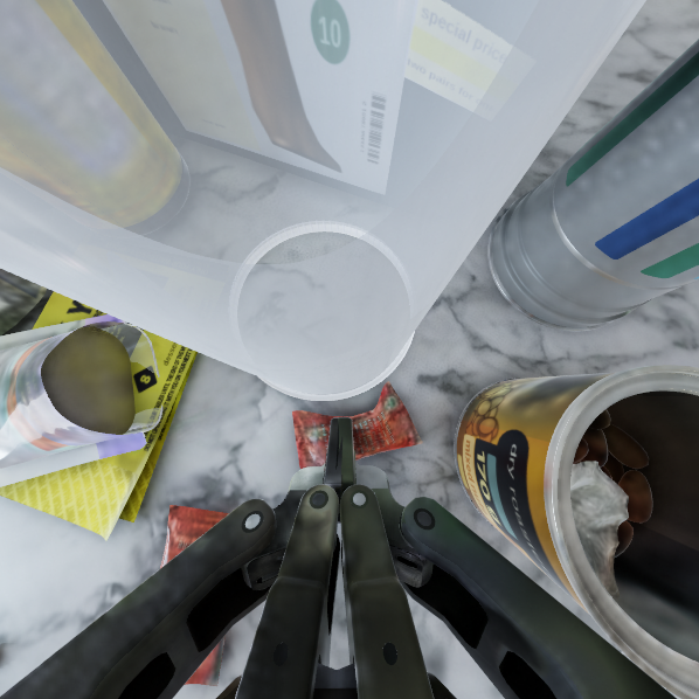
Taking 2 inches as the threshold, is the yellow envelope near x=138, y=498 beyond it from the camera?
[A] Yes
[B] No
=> A
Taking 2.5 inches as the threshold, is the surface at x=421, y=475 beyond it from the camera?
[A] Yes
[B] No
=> A
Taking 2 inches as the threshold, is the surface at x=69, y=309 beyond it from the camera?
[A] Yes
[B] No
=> A
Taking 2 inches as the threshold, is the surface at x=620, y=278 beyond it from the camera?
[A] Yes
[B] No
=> A
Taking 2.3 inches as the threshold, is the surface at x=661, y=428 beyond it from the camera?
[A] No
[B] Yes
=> B
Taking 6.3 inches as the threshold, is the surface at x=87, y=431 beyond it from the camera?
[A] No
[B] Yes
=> A
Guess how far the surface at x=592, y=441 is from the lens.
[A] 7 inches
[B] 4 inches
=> B
